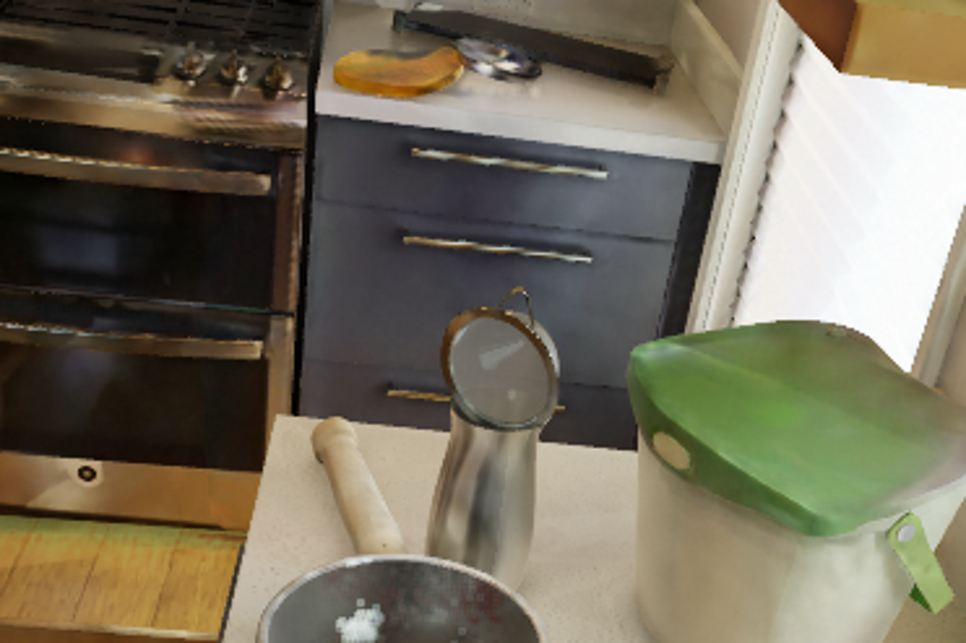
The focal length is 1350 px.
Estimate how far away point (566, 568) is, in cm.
116.0
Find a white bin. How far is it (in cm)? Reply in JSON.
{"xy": [821, 501], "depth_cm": 89.2}
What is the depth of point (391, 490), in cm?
122.1
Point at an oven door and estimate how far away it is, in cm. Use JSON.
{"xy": [193, 238], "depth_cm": 227.2}
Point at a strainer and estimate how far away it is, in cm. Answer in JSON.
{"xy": [477, 355], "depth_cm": 106.8}
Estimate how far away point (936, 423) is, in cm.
97.5
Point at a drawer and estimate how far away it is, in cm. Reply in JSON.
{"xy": [436, 186], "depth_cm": 233.4}
